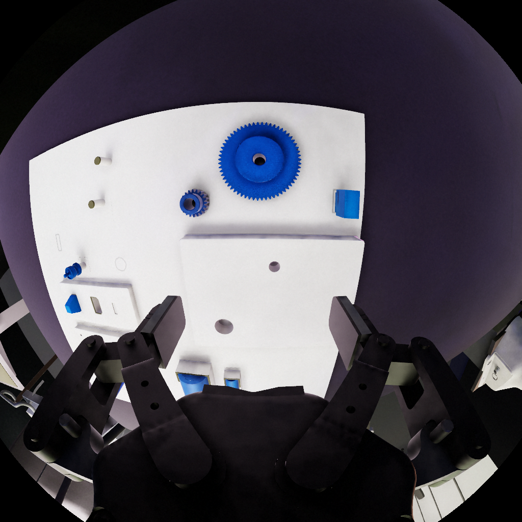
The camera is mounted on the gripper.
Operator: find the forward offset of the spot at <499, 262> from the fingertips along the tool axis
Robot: That'd be 0.074 metres.
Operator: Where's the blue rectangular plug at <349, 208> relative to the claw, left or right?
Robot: For the blue rectangular plug at <349, 208>, it's right.
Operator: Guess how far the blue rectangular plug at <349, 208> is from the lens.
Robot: 0.145 metres or so.
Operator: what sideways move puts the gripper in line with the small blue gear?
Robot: Should be 0.053 metres to the left.
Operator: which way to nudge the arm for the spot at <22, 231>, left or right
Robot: Easy: left.
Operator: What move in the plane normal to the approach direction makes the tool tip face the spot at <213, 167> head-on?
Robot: Shift it 0.035 metres to the left and 0.082 metres up.
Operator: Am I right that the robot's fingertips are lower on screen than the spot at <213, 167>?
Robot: Yes.
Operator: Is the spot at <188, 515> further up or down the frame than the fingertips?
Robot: The spot at <188, 515> is further down in the frame.
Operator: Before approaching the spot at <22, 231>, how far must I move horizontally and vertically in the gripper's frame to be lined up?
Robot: The alignment correction needed for the spot at <22, 231> in gripper coordinates is 0.343 metres to the left and 0.047 metres up.
